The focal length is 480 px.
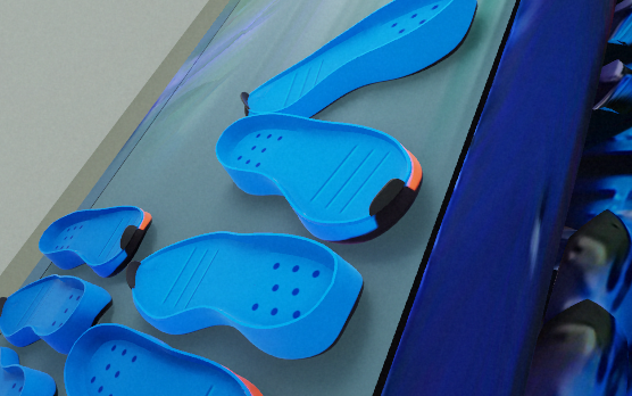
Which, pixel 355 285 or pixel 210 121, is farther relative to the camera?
pixel 210 121

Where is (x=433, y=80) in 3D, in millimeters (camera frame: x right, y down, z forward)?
(92, -95, 414)

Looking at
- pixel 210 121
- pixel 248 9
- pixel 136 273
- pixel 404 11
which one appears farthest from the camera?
pixel 248 9

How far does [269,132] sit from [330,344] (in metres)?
0.237

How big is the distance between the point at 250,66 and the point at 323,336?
0.486 metres

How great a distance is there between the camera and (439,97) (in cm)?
39.5

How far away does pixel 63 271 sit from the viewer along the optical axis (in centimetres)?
59.7

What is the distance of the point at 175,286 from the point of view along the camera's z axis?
0.400 m

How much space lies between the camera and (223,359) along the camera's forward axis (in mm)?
335

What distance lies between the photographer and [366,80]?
1.489ft

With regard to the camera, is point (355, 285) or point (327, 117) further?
point (327, 117)

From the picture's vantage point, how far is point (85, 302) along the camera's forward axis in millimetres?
426

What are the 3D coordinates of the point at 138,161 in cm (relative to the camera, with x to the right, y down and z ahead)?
(-27.1, -5.7, 69.9)

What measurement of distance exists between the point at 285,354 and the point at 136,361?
0.132 metres

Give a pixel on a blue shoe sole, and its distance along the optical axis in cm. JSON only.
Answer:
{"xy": [374, 178], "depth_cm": 34.9}

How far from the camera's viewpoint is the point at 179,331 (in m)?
0.367

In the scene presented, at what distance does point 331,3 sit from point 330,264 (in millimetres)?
453

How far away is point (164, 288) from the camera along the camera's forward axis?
40.4cm
